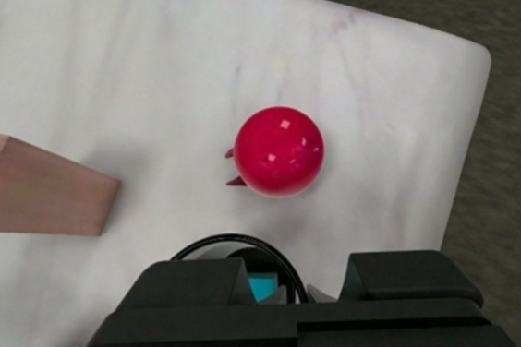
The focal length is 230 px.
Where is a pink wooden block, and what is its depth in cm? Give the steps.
Position in the image: (43, 185)
Edge pixels: (13, 232), (29, 143)
Span in pixels = √((29 − 13)² + (232 − 143)²) = 90 px
Physical span ≈ 6.1 cm
Distance = focal length × physical span ÷ span in pixels = 230 × 6.1 ÷ 90 = 15.6 cm
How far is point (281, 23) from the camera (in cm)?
30.7
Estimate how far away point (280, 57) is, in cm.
29.0
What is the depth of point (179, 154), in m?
0.252
